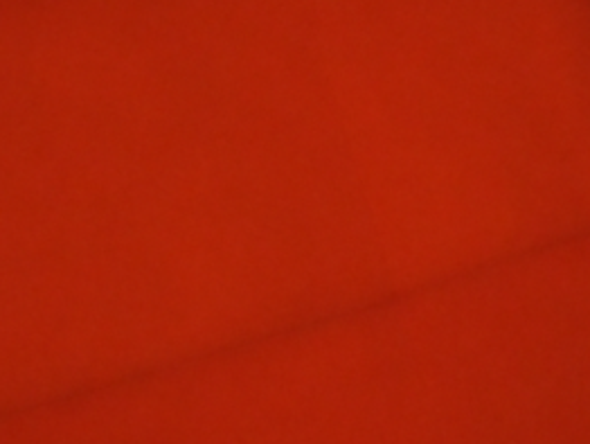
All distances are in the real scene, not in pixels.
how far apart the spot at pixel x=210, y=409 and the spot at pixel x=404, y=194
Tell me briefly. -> It comes to 5.6 centimeters.
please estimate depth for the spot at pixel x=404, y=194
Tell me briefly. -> About 28.4 centimeters from the camera.
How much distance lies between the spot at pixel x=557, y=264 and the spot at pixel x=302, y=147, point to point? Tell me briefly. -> Estimated: 5.8 centimeters.
